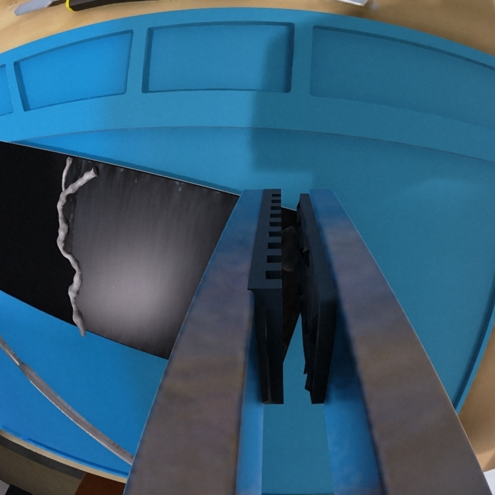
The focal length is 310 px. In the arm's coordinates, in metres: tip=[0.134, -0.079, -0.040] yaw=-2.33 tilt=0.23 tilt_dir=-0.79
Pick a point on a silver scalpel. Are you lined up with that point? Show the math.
Silver scalpel: pixel (2, 343)
Where the gripper would land: (285, 215)
Error right in the image ≈ -0.170 m
Error up in the image ≈ -0.069 m
Image right, in the arm's axes = (cos(yaw), sin(yaw)) = (cos(-2.33), sin(-2.33)) = (-0.688, -0.725)
Image up, in the arm's axes = (-sin(yaw), cos(yaw)) = (0.725, -0.688)
Move = error right × image right + error up × image up = -0.170 × (-0.688, -0.725) + (-0.069) × (0.725, -0.688) = (0.067, 0.171) m
Goal = tip + move = (0.134, -0.079) + (0.067, 0.171) = (0.201, 0.092) m
Length of the move = √(0.067² + 0.171²) = 0.184 m
Lined up (within 0.02 m)? 0.184 ≥ 0.02, so no
